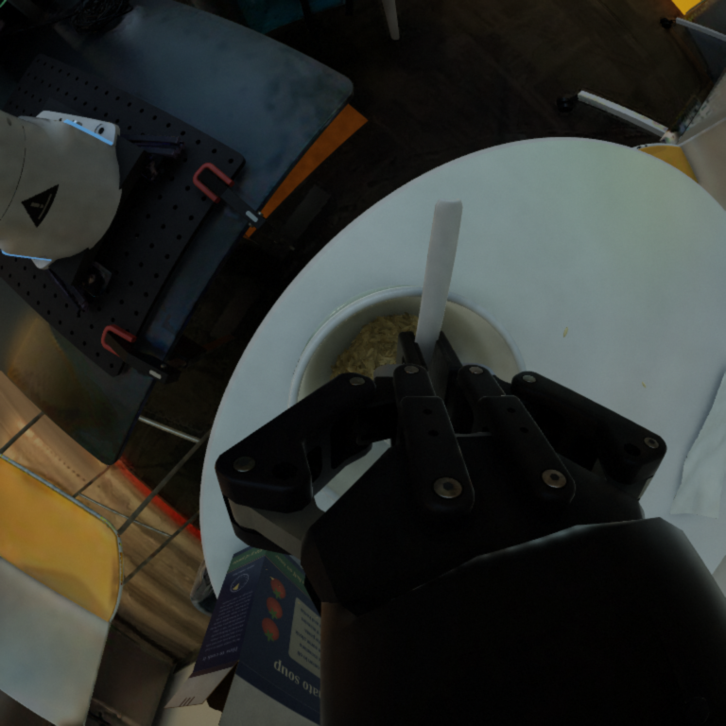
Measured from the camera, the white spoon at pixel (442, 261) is 125 millimeters away.
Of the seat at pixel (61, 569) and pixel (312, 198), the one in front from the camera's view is the seat at pixel (61, 569).
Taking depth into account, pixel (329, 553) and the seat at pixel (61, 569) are 1023 millimeters apart.
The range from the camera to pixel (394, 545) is 66 millimeters.
